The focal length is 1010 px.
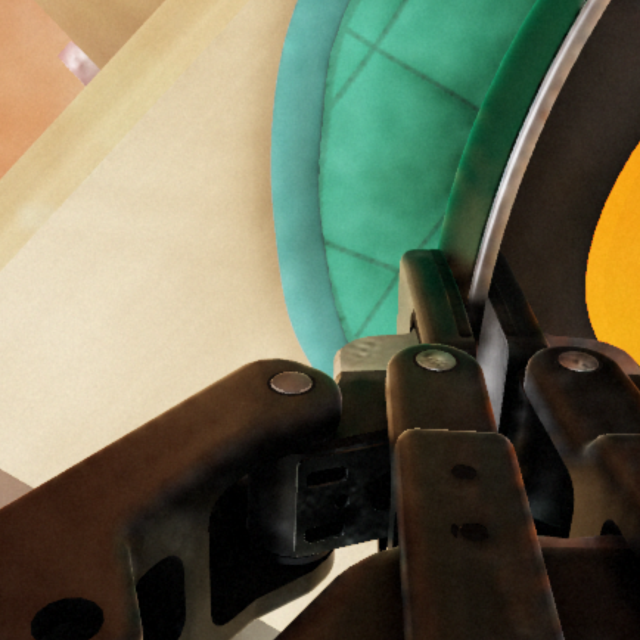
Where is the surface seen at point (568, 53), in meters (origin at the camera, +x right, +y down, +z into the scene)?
(0.034, -0.036, 0.137)

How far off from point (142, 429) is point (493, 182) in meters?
0.064

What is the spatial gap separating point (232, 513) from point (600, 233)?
0.337 feet

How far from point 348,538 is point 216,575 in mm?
17

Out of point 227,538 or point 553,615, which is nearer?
point 553,615

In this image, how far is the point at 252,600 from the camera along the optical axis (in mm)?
119

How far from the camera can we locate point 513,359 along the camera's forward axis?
135mm

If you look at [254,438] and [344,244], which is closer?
[254,438]

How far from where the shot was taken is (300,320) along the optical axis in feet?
0.672

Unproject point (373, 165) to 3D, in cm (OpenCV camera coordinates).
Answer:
(1.0, -2.9, 19.3)

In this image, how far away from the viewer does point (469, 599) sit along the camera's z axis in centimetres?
8.0

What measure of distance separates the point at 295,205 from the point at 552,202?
4.8cm

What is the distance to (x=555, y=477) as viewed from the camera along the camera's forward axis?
0.128 meters

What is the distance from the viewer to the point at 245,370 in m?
0.122

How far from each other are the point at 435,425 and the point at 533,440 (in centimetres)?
2.2

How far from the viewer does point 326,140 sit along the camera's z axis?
0.623 ft

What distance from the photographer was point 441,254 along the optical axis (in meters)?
0.162

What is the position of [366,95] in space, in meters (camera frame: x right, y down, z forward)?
(0.009, -0.042, 0.188)

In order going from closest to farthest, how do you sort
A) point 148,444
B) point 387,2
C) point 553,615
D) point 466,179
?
1. point 553,615
2. point 148,444
3. point 466,179
4. point 387,2

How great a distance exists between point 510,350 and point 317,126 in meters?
0.071

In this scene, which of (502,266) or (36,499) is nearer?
(36,499)

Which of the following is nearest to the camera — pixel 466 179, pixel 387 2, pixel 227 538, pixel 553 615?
pixel 553 615

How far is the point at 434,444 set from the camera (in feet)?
0.330
